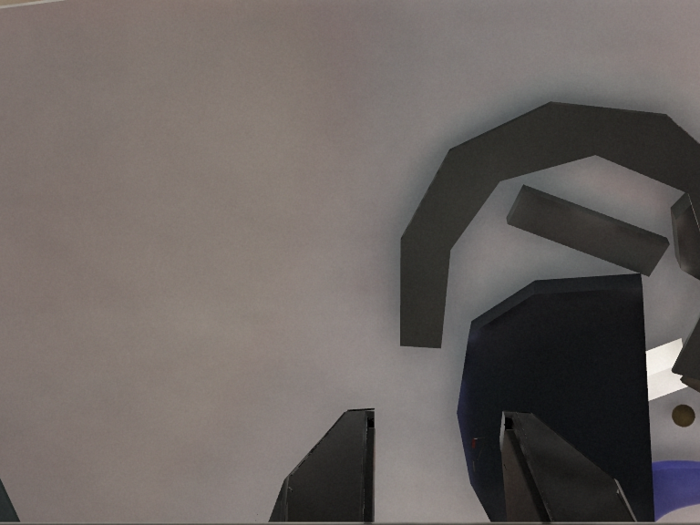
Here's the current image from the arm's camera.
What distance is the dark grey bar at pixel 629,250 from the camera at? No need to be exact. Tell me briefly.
About 14cm.
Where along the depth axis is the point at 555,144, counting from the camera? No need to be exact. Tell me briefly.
13cm.
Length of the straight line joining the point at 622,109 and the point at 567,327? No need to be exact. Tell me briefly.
About 3cm, straight-line.
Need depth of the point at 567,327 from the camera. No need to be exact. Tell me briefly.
Looks like 15cm.
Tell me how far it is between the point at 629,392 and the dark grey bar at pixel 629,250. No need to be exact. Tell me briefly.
2cm
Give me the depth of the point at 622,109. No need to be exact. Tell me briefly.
Its depth is about 13cm.
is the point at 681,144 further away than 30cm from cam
no
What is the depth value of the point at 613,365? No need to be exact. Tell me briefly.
Close to 15cm.
